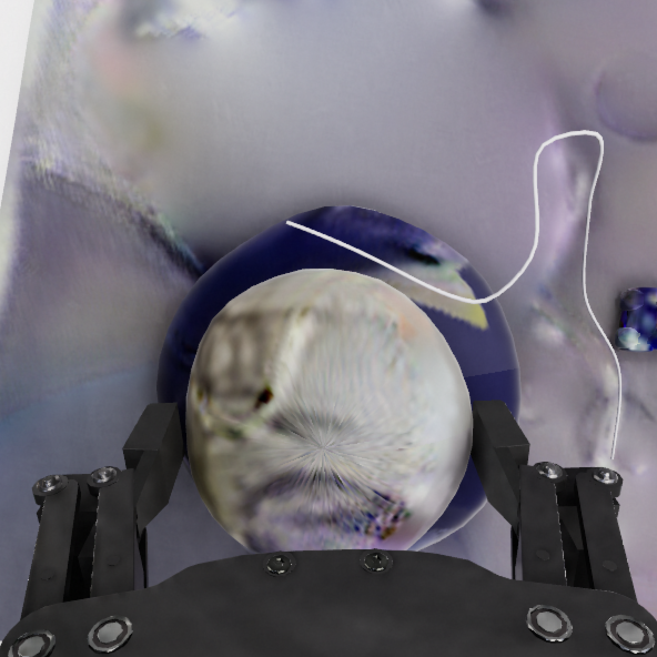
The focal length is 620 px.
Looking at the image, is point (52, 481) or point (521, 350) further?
point (521, 350)

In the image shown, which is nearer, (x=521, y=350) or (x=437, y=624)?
(x=437, y=624)

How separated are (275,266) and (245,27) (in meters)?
0.088

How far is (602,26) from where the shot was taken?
205 millimetres

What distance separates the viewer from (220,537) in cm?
20.3

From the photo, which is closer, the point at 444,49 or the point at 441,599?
the point at 441,599

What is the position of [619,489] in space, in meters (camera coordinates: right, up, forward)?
(0.056, -0.031, 0.119)

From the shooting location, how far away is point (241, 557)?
0.318 ft

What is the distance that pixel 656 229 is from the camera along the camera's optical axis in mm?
205

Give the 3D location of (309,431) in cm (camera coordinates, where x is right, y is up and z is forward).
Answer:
(-0.4, -2.2, 12.9)

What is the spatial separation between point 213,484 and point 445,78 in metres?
0.149

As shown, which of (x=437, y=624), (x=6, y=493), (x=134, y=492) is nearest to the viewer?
(x=437, y=624)

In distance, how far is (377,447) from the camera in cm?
12.9

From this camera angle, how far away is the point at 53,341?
20.3 cm

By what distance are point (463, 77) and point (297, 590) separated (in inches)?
6.84

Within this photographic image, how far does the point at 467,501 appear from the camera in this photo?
0.173 meters

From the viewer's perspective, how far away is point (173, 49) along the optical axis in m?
0.203

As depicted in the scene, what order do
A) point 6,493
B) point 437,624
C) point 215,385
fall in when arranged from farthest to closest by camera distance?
point 6,493 → point 215,385 → point 437,624

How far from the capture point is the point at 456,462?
140 millimetres

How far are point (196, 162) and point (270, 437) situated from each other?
111 millimetres

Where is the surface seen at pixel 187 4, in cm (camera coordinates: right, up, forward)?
(-4.7, 10.7, 20.3)

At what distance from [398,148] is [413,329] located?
0.291 feet

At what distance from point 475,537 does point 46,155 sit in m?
0.190
